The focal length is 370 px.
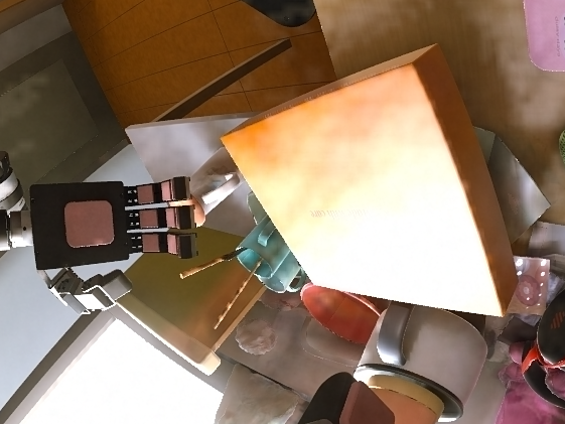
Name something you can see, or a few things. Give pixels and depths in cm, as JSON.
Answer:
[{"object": "paper slip", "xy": [545, 243], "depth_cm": 33.6}, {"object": "pale orange box", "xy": [357, 150], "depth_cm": 31.5}]

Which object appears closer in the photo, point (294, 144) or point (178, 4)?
point (294, 144)

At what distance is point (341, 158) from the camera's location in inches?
13.22

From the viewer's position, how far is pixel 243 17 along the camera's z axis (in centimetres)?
127.3

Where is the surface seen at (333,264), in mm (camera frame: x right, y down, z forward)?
(66, 68, 472)

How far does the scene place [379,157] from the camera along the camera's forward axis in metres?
0.302

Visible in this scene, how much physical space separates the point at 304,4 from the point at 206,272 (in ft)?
2.019

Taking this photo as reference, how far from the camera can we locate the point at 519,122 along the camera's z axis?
0.915ft

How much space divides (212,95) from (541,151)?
0.899 meters

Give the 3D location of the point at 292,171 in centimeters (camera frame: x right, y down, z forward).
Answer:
(1.1, -4.4, 40.5)

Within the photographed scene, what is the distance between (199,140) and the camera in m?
0.704

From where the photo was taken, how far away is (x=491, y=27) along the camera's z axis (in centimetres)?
24.1

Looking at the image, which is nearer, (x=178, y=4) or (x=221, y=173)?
(x=221, y=173)

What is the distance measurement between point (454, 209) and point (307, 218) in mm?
200

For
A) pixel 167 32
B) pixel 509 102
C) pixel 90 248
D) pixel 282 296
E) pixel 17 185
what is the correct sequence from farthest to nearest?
pixel 167 32
pixel 282 296
pixel 17 185
pixel 90 248
pixel 509 102

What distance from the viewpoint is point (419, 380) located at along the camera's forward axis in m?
0.397

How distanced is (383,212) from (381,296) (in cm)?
14.9

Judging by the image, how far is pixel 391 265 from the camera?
38.6cm
